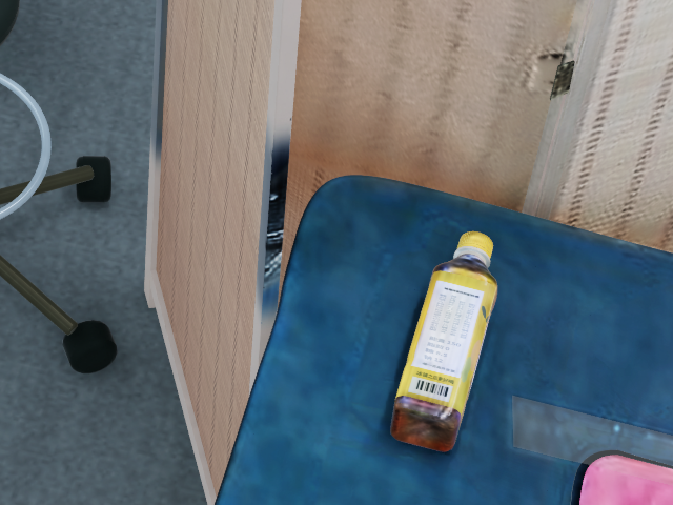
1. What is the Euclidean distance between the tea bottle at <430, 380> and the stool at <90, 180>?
115 centimeters
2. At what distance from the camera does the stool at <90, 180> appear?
297 centimeters
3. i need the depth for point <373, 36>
224 centimeters
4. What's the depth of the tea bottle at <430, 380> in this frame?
191 centimeters
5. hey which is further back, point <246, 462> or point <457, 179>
point <457, 179>
